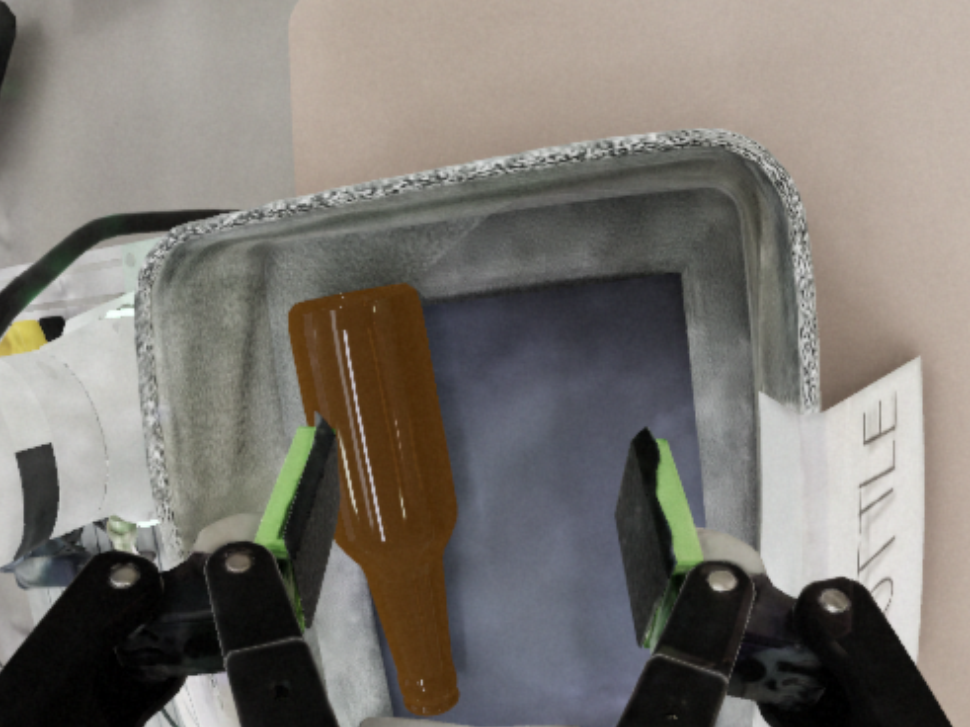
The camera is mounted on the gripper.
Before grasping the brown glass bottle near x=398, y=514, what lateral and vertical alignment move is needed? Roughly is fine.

3 cm to the left, then 9 cm down

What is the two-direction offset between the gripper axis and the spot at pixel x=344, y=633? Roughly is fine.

6 cm to the left, then 19 cm down

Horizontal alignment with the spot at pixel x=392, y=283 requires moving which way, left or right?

left

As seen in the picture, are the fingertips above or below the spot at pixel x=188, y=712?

above

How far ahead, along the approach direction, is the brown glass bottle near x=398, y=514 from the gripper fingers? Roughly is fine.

8 cm

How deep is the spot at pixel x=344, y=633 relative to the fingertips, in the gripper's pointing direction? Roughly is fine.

10 cm

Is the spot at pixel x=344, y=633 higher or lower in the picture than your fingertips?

lower

